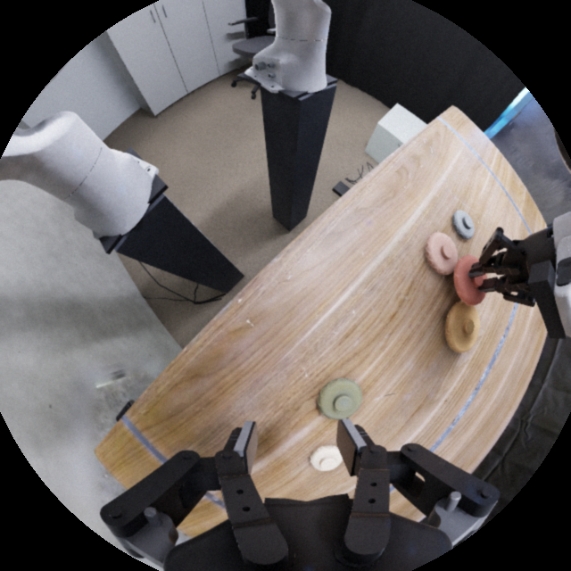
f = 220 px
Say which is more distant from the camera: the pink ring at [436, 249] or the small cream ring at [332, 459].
the pink ring
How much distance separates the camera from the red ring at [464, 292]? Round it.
26 centimetres
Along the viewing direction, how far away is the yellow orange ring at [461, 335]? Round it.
28 centimetres
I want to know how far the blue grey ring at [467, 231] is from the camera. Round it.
30 centimetres
